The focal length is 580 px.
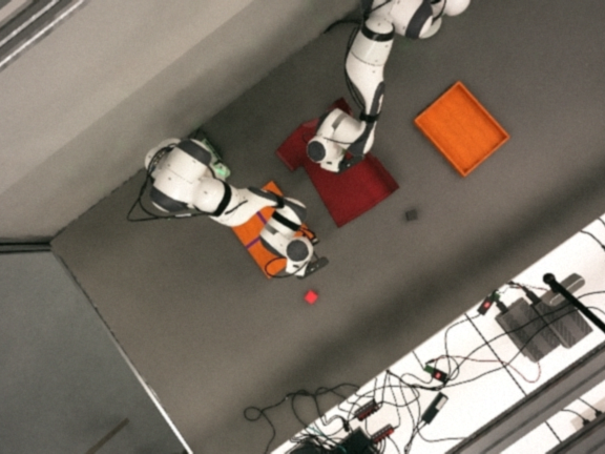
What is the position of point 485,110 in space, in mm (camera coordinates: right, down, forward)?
(693, -439, 2206)

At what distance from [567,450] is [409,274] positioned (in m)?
1.262

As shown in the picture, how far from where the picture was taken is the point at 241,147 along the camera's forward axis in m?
2.298

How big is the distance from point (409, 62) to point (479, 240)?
73.9 centimetres

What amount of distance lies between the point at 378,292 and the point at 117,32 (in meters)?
1.359

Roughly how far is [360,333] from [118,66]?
1.325 metres

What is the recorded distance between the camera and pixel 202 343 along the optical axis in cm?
229.3

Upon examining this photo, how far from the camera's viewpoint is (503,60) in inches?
88.39

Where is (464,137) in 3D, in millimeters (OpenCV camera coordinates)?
(624, -345, 2244)

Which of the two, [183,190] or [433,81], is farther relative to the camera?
[433,81]

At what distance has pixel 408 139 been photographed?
7.417 feet

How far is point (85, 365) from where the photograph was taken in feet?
10.114

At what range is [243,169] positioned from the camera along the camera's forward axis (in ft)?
7.534

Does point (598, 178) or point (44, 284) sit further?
point (44, 284)

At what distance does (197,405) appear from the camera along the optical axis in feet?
7.511

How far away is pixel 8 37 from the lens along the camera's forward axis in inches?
42.69

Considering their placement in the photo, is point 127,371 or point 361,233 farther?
point 127,371
